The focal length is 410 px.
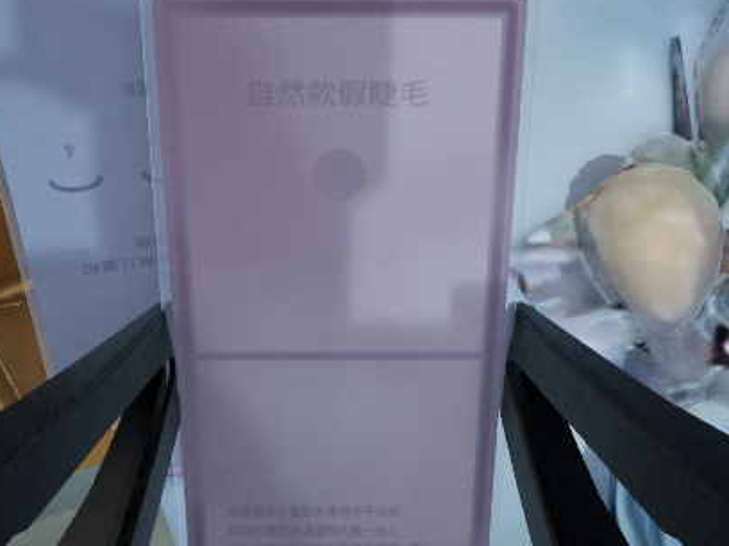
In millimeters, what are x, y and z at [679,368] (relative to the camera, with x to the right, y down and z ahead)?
(150, 42, 220)

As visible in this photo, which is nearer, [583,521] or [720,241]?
[583,521]

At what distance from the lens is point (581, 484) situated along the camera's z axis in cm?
8.3

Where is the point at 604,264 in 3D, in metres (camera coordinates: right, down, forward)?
(0.094, -0.006, 0.175)

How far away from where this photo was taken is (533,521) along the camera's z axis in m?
0.08

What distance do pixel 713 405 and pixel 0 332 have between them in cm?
36.2

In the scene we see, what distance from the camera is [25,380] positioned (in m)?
0.23

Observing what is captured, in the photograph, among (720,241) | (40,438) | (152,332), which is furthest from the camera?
(720,241)

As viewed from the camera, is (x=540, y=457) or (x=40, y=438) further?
(x=540, y=457)

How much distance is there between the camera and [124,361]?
67mm

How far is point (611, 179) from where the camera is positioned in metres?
0.17

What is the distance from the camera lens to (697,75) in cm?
18.2

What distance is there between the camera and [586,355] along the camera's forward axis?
75 millimetres

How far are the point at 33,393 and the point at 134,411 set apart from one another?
1.05 inches

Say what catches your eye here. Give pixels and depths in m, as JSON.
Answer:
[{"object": "beige makeup sponge", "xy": [670, 232], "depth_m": 0.152}, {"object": "pink eyelash box", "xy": [292, 347], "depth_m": 0.088}]

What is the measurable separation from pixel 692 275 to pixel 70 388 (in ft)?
0.62

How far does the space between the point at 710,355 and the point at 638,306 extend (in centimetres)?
7.6

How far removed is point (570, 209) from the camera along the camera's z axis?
7.21 inches
